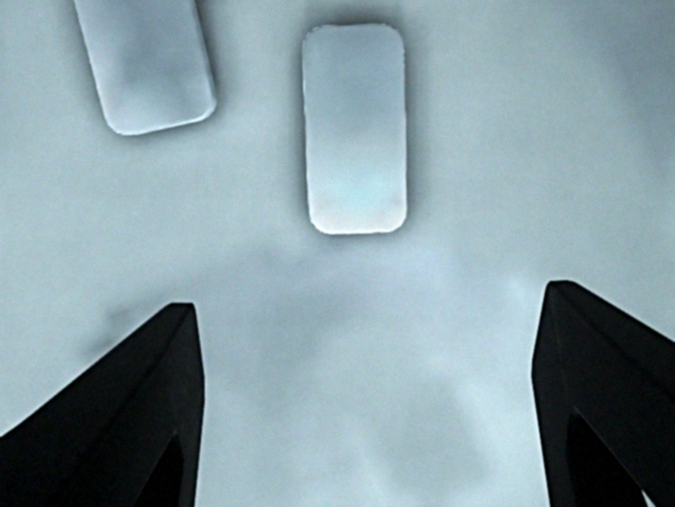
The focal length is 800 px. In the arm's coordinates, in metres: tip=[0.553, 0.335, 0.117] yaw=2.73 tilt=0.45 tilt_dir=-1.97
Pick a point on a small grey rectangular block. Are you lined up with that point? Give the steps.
Small grey rectangular block: pixel (347, 57)
Going straight down, the gripper lands at: (358, 253)
Gap right in the image ≈ -0.002 m
Gap up in the image ≈ 0.035 m
Image right, in the arm's axes = (cos(yaw), sin(yaw)) = (cos(2.73), sin(2.73)) = (-0.916, 0.400)
Image up, in the arm's axes = (-sin(yaw), cos(yaw)) = (-0.400, -0.916)
Move = gap right × image right + gap up × image up = -0.002 × (-0.916, 0.400) + 0.035 × (-0.400, -0.916) = (-0.012, -0.033) m
Goal = tip + move = (0.553, 0.335) + (-0.012, -0.033) = (0.541, 0.302) m
Distance to move = √((-0.012)² + (-0.033)²) = 0.035 m
Lined up (within 0.02 m)? 0.035 ≥ 0.02, so no
